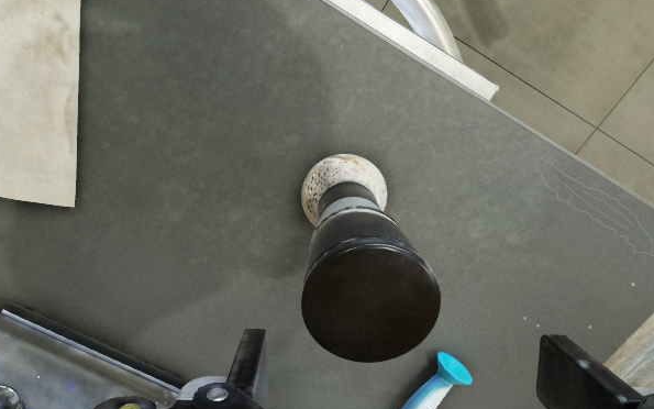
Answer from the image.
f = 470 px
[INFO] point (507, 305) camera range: 15.0 inches.
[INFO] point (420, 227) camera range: 14.0 inches.
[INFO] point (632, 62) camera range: 46.0 inches.
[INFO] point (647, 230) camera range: 14.3 inches.
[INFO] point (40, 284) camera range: 14.1 inches.
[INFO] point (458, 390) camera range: 16.1 inches.
